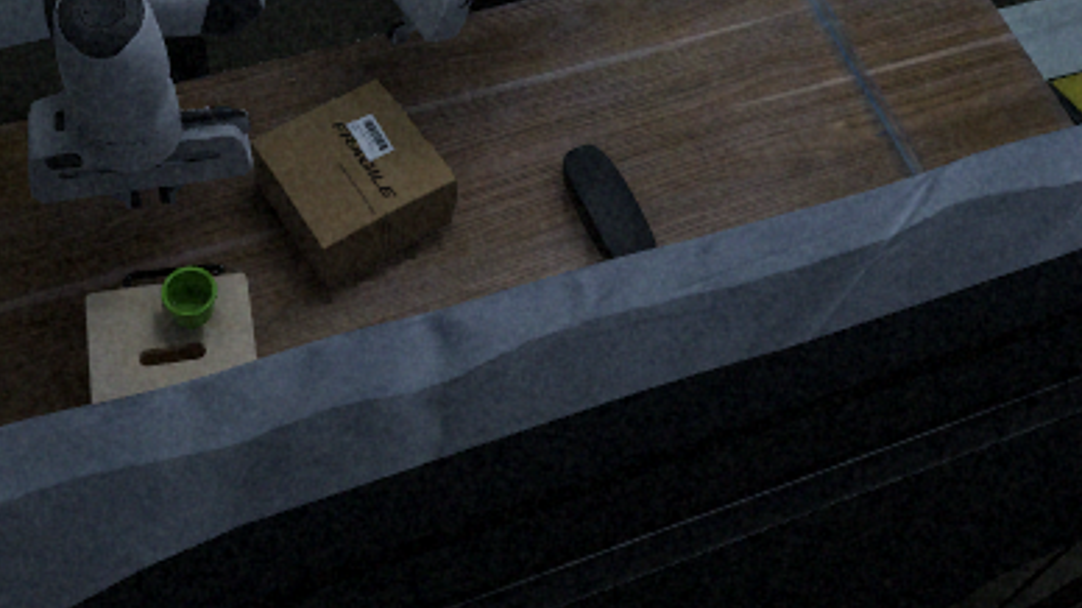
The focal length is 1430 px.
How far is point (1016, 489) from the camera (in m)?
0.998
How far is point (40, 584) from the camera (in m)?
0.601
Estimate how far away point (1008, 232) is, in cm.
65.9
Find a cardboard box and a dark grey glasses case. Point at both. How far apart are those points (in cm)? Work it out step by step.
Cardboard box: at (324, 165), depth ≈ 145.1 cm
Dark grey glasses case: at (614, 207), depth ≈ 151.3 cm
Offset in the image plane ≈ 30.4 cm
Depth offset = 151.3 - 145.1 = 6.2 cm
Total distance = sqrt(offset in the image plane^2 + depth offset^2) = sqrt(30.4^2 + 6.2^2) = 31.0 cm
